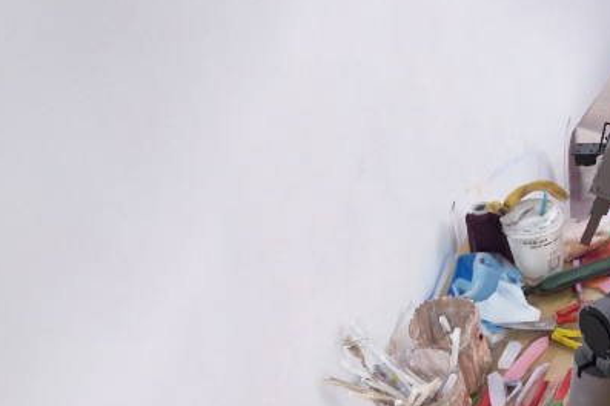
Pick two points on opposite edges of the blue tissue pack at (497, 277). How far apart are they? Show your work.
Real size ≈ 10.3 cm
Edges: (452, 277), (523, 277)
Apparent size = 523 − 452 = 71 px
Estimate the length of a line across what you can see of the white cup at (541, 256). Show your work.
Real size ≈ 6.9 cm
Edges: (515, 262), (563, 252)
Apparent size = √((563 − 515)² + (262 − 252)²) = 49 px
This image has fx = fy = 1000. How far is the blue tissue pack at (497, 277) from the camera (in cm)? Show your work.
Distance from the camera = focal length × real size / apparent size = 1000 × 10.3 / 71 = 145.1 cm
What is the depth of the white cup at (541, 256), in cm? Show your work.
Distance from the camera = focal length × real size / apparent size = 1000 × 6.9 / 49 = 140.8 cm
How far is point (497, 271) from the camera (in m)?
1.478
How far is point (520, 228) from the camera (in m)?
1.425
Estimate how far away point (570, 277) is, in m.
1.443
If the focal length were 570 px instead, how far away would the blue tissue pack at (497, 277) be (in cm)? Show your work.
Distance from the camera = focal length × real size / apparent size = 570 × 10.3 / 71 = 82.7 cm
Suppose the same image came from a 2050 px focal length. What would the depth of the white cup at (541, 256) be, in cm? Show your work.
Distance from the camera = focal length × real size / apparent size = 2050 × 6.9 / 49 = 288.7 cm
